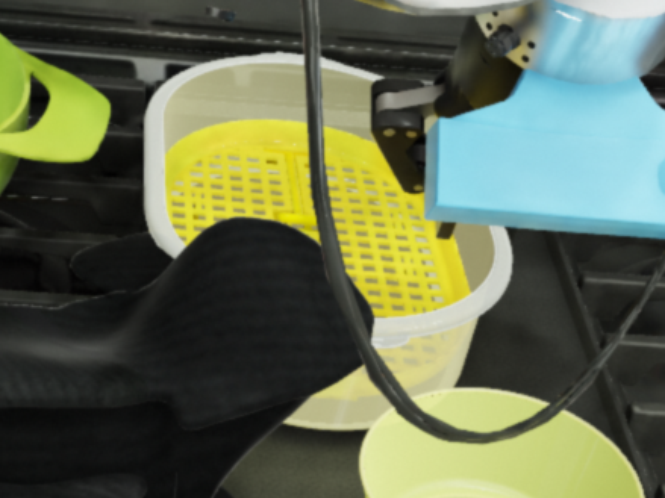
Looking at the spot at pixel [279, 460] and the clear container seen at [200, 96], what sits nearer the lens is the spot at pixel [279, 460].
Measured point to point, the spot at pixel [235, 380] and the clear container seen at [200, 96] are twelve inches apart.
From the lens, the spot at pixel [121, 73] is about forty-one inches away.
